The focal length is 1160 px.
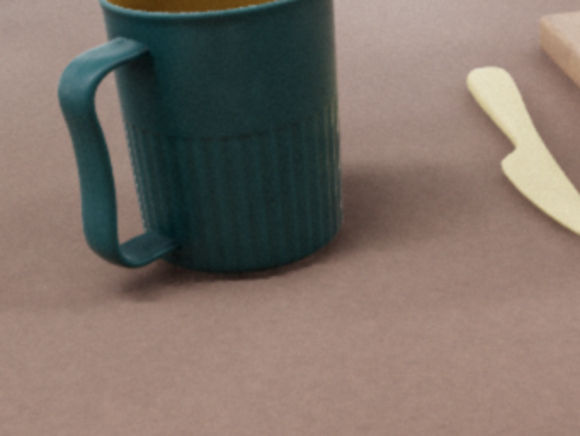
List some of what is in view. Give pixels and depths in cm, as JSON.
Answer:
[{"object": "yellow knife", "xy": [483, 84], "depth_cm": 54.6}, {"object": "teal cup", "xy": [176, 29], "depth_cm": 37.3}]

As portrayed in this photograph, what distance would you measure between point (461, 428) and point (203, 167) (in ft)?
0.424

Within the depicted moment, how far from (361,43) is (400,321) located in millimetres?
296

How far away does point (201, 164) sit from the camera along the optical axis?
0.394 meters

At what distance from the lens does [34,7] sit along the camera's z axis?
30.39 inches

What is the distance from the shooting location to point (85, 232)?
399 millimetres

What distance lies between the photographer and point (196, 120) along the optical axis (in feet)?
1.267

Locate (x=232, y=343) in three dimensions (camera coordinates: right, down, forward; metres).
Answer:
(-0.019, 0.041, 0.377)

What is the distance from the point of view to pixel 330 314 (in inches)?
15.28

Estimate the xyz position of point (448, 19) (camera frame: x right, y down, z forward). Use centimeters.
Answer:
(9.2, -11.5, 67.3)

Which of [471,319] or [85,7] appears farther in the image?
[85,7]

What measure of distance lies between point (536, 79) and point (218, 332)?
261 mm

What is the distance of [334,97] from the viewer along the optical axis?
0.412 meters

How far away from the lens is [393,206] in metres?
0.458

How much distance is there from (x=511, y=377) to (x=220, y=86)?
13.2 centimetres

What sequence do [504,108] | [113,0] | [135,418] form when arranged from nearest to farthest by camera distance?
[135,418]
[113,0]
[504,108]

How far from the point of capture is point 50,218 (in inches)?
18.68

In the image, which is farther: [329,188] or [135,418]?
[329,188]
